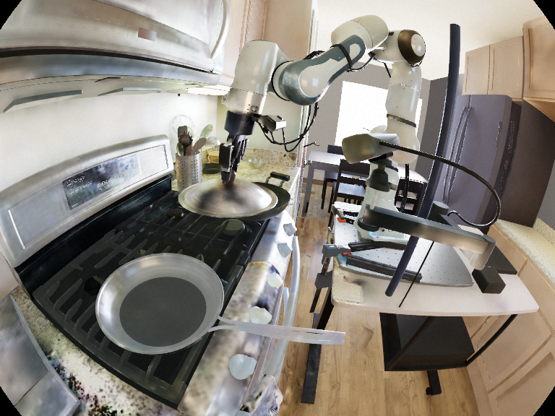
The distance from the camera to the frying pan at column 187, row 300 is 41.9 centimetres.
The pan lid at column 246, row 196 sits 54.5 centimetres from the camera.
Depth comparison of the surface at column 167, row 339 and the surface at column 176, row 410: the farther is the surface at column 167, row 339.
